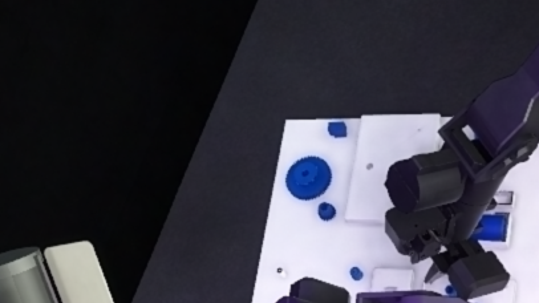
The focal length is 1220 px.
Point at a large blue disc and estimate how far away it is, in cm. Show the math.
Location: (308, 170)
Opposite edges: (292, 194), (325, 161)
Size in pixels = √((325 - 292)² + (194 - 161)²) = 47 px
Physical size ≈ 6.2 cm
Distance from the camera = focal length · physical size / size in pixels = 1220 · 6.2 / 47 = 160.9 cm
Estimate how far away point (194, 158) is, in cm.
174.8
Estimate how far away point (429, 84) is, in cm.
162.4
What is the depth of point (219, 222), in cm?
169.5
